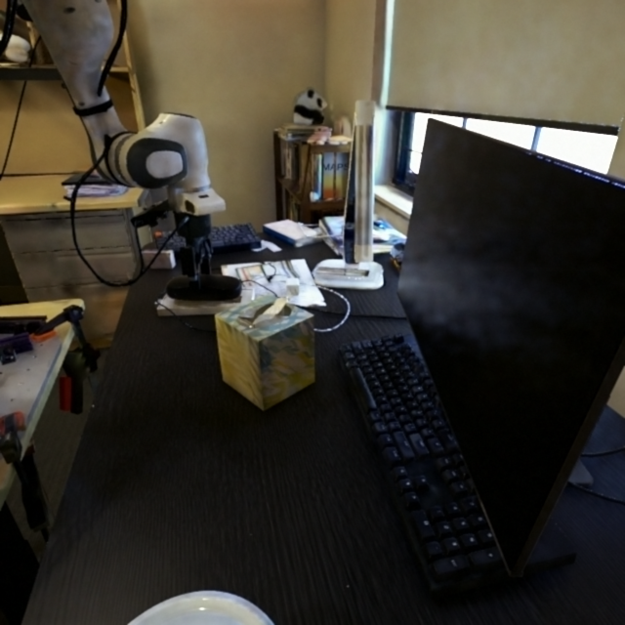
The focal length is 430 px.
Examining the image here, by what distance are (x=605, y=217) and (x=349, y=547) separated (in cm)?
40.2

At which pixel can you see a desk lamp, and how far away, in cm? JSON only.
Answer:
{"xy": [357, 209], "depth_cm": 99.5}

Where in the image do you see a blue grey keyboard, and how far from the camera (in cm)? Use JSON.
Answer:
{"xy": [227, 238], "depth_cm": 131.5}

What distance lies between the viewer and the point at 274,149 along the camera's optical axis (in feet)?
8.498

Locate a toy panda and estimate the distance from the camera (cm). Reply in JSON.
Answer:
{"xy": [306, 109], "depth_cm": 212.4}

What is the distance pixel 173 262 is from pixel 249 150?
1620 mm

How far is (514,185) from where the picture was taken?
385mm

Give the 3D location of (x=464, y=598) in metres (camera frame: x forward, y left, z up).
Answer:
(0.425, -0.149, -0.281)

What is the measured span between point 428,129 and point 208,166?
2153 mm

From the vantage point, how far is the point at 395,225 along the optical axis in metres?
1.707

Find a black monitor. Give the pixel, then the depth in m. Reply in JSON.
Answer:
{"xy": [541, 315], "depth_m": 0.331}

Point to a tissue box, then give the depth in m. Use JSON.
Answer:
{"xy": [259, 333], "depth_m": 0.627}

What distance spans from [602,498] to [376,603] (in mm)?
311

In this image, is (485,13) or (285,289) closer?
(285,289)

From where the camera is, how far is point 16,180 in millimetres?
2271

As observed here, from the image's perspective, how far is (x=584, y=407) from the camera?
276 mm

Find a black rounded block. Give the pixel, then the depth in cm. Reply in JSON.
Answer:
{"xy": [209, 291], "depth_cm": 96.0}

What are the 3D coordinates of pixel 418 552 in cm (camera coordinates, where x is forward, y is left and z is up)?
(44.6, -11.0, -24.8)

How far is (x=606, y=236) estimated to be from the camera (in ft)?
0.867

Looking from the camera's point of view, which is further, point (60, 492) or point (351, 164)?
point (60, 492)

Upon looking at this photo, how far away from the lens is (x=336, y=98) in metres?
2.314

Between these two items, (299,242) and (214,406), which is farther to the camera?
(299,242)

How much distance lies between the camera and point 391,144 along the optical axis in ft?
6.317
